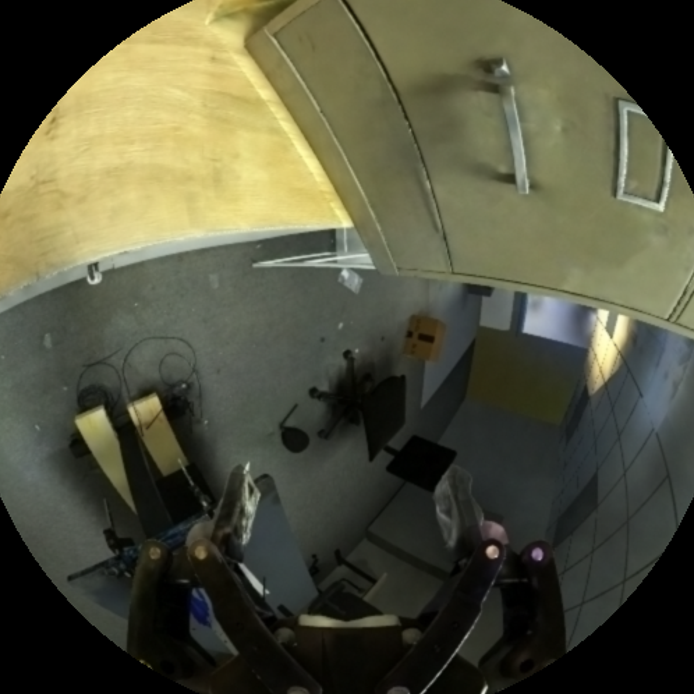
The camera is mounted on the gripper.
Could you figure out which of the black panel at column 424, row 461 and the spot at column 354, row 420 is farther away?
The spot at column 354, row 420 is further away.
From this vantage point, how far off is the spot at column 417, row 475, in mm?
The spot at column 417, row 475 sits about 1497 millimeters away.
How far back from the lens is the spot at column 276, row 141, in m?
0.208 meters or so.
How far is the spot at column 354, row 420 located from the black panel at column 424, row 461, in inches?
approx 26.1 inches
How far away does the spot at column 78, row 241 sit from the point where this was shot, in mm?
Around 106 millimeters.
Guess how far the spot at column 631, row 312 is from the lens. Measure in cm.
Looks like 16.9 centimeters.
